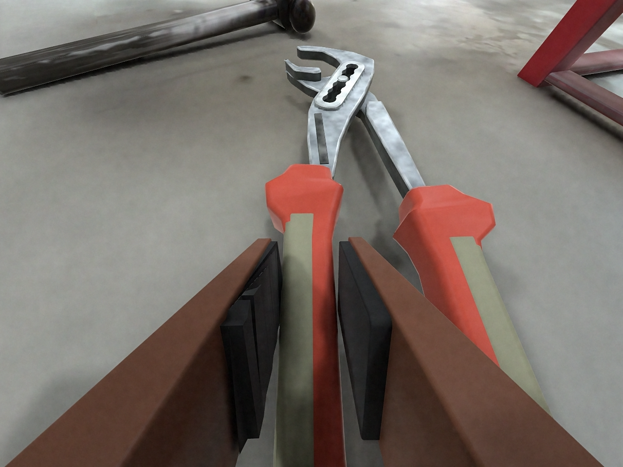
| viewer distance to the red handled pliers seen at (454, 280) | 6.4 cm |
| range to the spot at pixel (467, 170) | 13.3 cm |
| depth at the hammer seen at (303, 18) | 20.7 cm |
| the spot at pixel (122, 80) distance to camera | 17.1 cm |
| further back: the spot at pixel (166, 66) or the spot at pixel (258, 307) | the spot at pixel (166, 66) |
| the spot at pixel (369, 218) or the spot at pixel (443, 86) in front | the spot at pixel (369, 218) |
